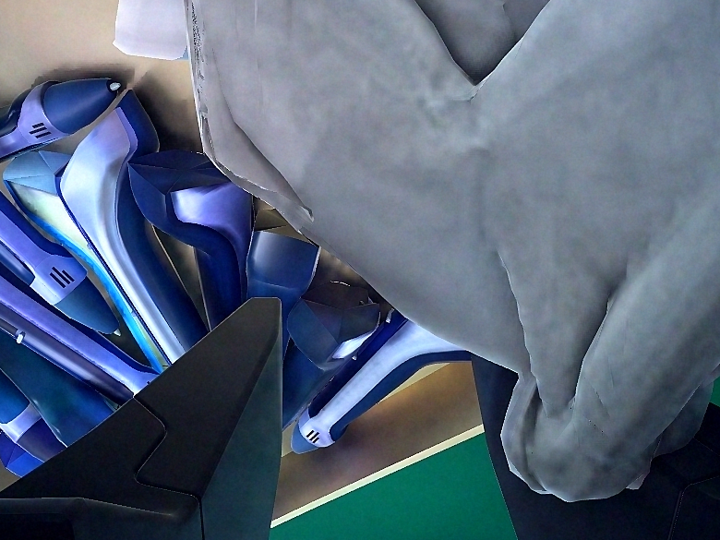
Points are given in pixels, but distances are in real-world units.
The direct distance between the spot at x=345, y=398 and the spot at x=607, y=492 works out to 0.325 m.
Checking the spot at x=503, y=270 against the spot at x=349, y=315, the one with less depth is the spot at x=503, y=270.
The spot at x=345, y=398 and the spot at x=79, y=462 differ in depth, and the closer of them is the spot at x=79, y=462.
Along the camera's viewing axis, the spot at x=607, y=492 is 0.063 m out.
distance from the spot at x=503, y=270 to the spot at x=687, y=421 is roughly 0.020 m
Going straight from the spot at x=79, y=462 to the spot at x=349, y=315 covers 0.273 m.
